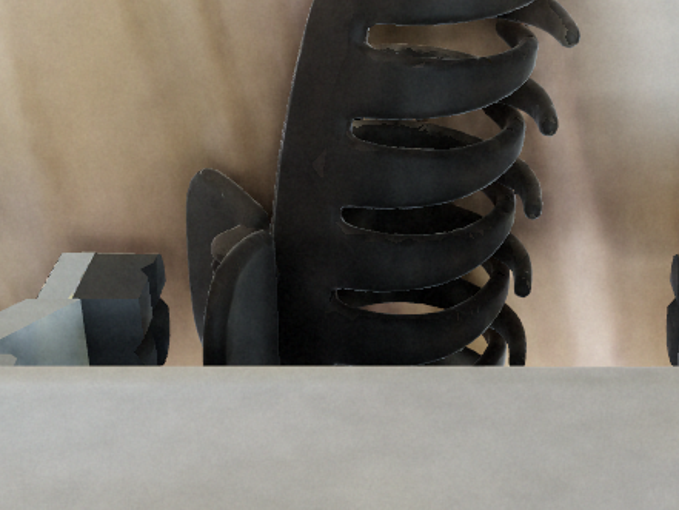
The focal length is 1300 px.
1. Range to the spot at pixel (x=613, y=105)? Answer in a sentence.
The camera sees the spot at pixel (x=613, y=105) at a depth of 8.0 inches.
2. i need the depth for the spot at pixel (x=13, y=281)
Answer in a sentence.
From the lens, the spot at pixel (x=13, y=281) is about 8.8 inches away.
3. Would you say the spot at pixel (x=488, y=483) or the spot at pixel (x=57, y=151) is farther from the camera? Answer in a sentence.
As for the spot at pixel (x=488, y=483) and the spot at pixel (x=57, y=151), the farther away is the spot at pixel (x=57, y=151).
